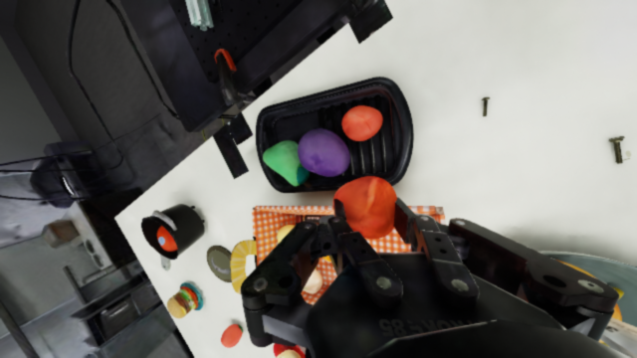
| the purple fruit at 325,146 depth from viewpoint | 26.3 cm |
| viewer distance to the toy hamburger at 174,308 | 54.1 cm |
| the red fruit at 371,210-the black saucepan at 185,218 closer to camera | the red fruit |
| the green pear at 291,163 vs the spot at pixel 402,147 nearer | the spot at pixel 402,147 |
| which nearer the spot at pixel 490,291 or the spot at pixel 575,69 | the spot at pixel 490,291 |
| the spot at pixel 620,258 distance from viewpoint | 23.0 cm |
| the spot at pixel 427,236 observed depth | 9.5 cm |
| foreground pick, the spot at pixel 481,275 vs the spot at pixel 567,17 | the spot at pixel 481,275 |
